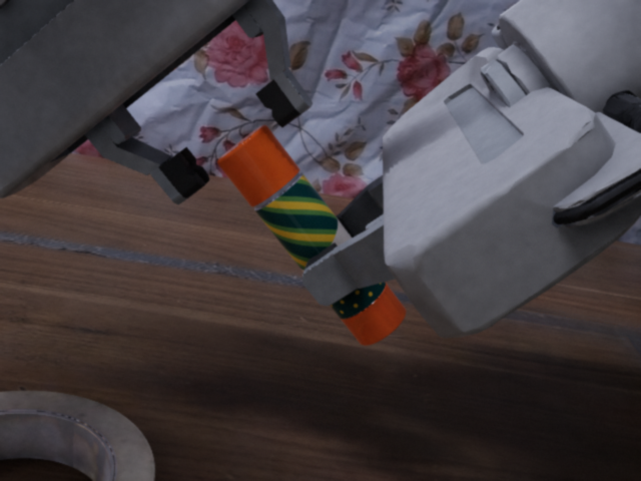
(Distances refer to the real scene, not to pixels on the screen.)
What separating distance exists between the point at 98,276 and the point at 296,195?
256 millimetres

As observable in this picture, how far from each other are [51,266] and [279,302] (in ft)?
0.548

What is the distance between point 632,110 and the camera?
0.678 ft

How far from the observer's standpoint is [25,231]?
1.776 ft

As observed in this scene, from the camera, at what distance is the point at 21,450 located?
299 mm

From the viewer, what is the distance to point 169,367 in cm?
38.7

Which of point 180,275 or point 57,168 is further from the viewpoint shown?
point 57,168

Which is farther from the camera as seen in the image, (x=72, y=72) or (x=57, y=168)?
(x=57, y=168)

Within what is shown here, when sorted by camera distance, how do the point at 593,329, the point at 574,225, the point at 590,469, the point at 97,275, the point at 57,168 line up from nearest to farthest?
the point at 574,225 < the point at 590,469 < the point at 97,275 < the point at 593,329 < the point at 57,168

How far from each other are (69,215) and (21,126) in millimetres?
331

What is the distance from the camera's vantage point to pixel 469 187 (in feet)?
0.658

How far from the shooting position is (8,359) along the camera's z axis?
372 millimetres

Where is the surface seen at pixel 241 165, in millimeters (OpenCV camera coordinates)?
(-32, -31, 277)

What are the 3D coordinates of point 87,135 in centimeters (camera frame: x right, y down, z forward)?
(-9.6, -4.3, 28.1)

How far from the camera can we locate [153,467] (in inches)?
10.72

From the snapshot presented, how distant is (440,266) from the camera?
19.2 cm
